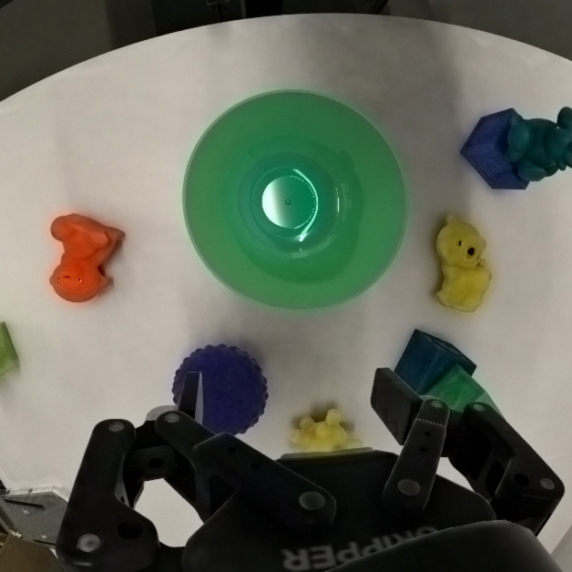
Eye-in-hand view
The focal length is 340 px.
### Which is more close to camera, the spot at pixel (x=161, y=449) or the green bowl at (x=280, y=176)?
The spot at pixel (x=161, y=449).

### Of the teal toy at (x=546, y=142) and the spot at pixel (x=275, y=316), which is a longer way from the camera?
The spot at pixel (x=275, y=316).

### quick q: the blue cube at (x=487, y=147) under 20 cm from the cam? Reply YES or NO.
NO.

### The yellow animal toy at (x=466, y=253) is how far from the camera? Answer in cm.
28.0 cm.

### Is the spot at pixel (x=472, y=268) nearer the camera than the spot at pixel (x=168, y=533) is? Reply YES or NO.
YES.

